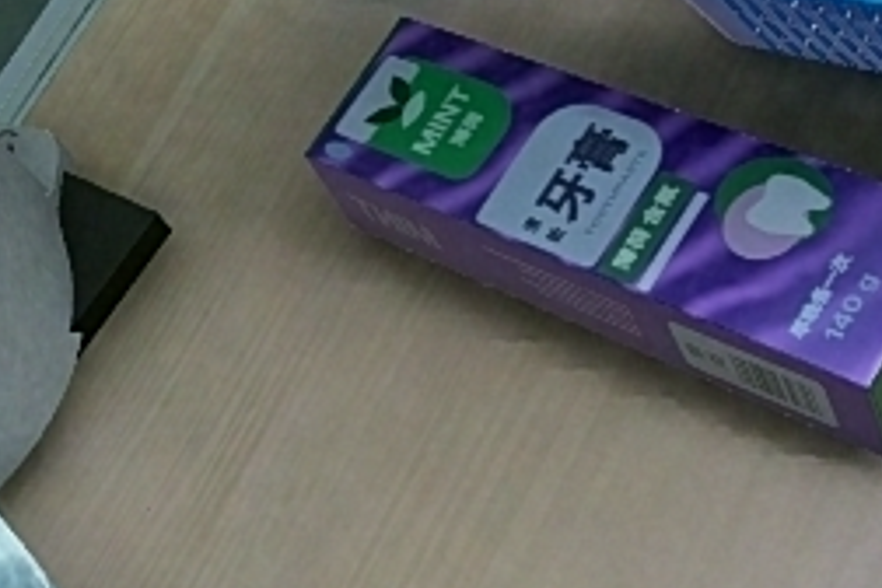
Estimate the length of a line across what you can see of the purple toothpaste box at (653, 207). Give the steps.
Physical size ≈ 6.5 cm
Edge pixels: (600, 331), (694, 115)
Size in the image = √((694 − 600)² + (331 − 115)²) = 236 px
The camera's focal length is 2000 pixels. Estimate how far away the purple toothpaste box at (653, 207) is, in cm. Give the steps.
Depth = focal length × physical size ÷ size in the image = 2000 × 6.5 ÷ 236 = 55.1 cm
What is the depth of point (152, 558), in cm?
58.0
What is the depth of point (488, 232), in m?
0.551
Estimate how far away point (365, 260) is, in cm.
61.3
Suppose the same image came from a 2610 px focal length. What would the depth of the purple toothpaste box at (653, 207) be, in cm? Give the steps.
Depth = focal length × physical size ÷ size in the image = 2610 × 6.5 ÷ 236 = 71.9 cm
